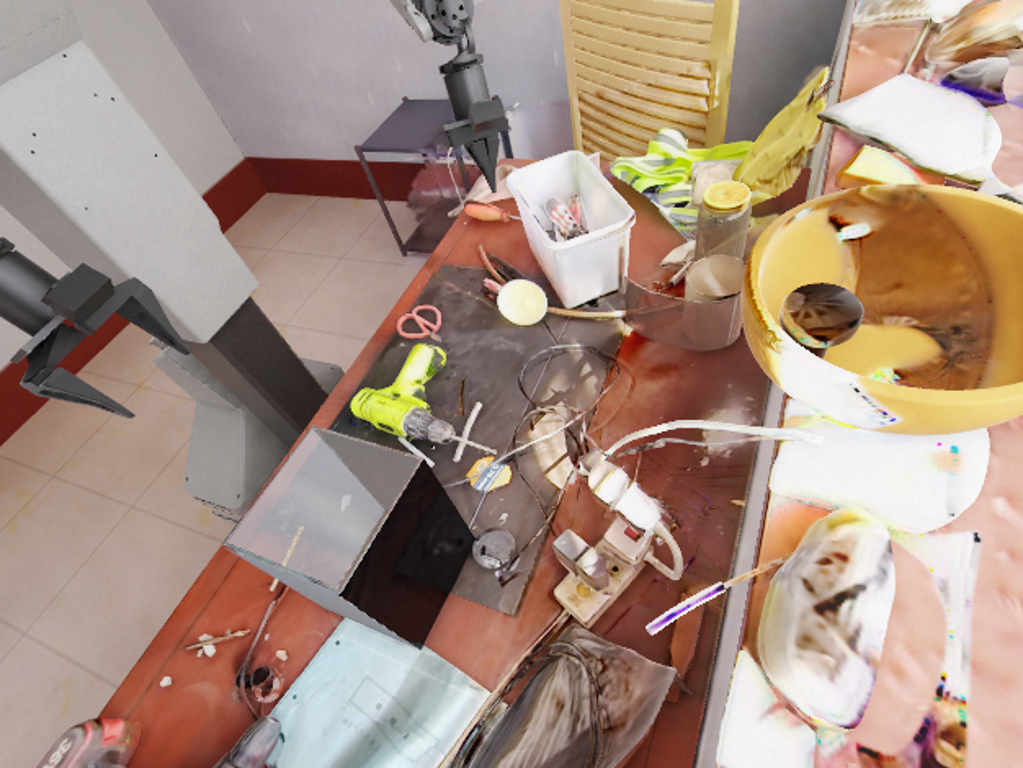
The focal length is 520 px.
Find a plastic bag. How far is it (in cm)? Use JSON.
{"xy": [556, 765], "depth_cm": 47.9}
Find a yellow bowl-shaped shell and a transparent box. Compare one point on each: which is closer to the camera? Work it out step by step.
Yellow bowl-shaped shell: pixel (966, 317), depth ≈ 46.5 cm
Transparent box: pixel (352, 515), depth ≈ 65.8 cm
Depths: 46.5 < 65.8
Answer: yellow bowl-shaped shell
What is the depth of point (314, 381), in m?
1.179
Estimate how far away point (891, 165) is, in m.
0.585
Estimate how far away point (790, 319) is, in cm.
43.6
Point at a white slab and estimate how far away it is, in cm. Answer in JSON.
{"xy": [899, 105], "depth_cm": 63.6}
